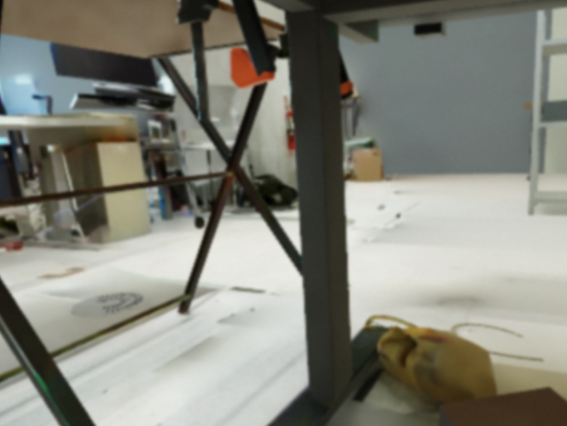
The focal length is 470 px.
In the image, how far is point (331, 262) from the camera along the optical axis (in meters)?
0.76

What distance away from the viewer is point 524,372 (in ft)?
2.87

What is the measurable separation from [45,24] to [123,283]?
3.369 feet

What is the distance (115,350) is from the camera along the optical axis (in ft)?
3.88

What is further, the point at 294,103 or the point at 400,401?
the point at 400,401

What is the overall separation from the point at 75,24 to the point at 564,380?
1.13 m

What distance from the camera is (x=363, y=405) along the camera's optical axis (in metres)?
0.82

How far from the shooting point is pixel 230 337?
1199mm

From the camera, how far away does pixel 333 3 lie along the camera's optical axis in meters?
0.70

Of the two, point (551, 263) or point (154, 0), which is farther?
point (551, 263)

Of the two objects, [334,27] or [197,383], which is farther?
[197,383]

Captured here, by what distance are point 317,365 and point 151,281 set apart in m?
1.11

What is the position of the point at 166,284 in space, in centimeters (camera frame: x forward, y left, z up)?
(171.6, 39.6, -25.6)

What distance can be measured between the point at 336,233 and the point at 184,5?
39.1 cm

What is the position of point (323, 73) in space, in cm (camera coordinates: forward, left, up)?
(72.2, -6.4, 20.5)

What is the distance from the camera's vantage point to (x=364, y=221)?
269.6 centimetres

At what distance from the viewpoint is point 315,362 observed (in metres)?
0.79
